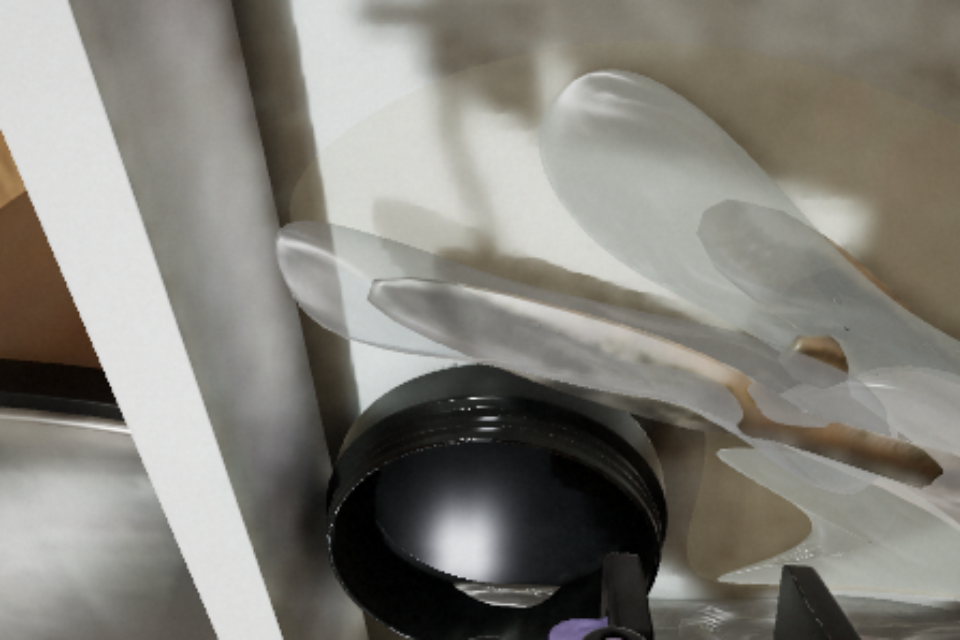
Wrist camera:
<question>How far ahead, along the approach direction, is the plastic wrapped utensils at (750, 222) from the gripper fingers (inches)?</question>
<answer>0.6</answer>
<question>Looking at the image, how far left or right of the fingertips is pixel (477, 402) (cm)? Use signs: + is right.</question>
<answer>-5.3</answer>
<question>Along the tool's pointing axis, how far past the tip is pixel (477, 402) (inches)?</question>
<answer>0.9</answer>
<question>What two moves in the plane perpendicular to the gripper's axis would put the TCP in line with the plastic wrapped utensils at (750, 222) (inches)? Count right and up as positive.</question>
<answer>[0.4, 3.3]</answer>
